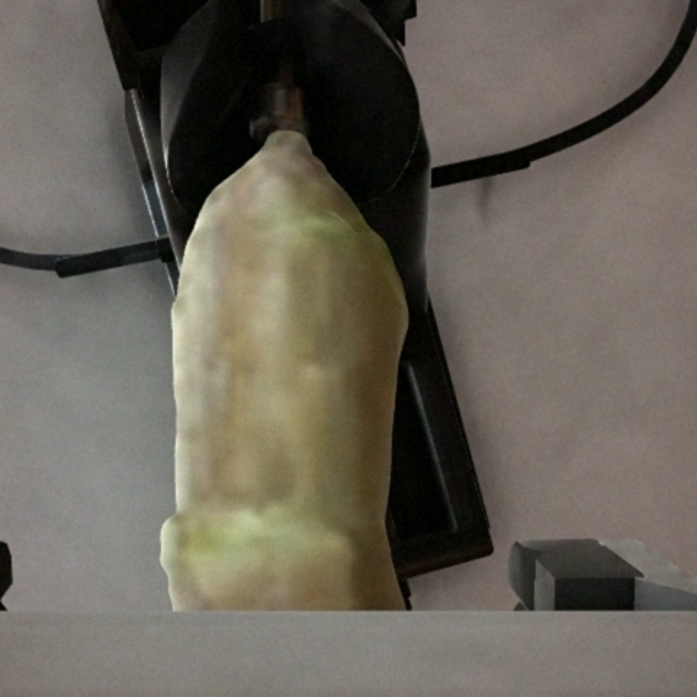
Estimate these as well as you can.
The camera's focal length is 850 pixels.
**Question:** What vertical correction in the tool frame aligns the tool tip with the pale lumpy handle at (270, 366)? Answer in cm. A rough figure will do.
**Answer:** up: 3 cm

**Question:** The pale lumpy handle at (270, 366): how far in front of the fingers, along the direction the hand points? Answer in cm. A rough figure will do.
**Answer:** about 2 cm

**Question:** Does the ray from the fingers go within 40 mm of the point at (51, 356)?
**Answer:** nope

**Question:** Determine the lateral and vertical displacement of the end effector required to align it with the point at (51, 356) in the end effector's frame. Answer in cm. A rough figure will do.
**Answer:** left: 7 cm, up: 2 cm

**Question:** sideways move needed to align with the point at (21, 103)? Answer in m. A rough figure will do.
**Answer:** left: 0.08 m

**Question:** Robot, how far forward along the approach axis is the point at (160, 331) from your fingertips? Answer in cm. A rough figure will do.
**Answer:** about 15 cm

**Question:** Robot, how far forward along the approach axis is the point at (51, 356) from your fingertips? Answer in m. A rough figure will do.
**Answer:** about 0.15 m

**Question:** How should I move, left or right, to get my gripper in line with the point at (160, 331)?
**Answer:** left

